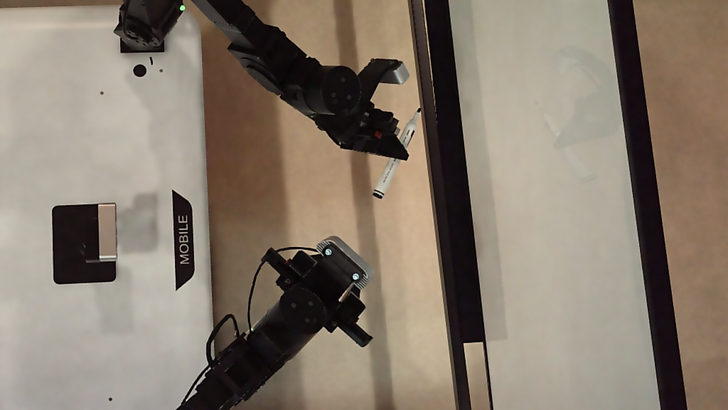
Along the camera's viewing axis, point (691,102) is 2.93 metres out.
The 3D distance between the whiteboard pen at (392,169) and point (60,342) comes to 0.51 metres.
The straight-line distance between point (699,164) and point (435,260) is 0.56 metres.
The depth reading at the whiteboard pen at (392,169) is 2.00 metres.
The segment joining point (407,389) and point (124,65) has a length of 0.96 metres.
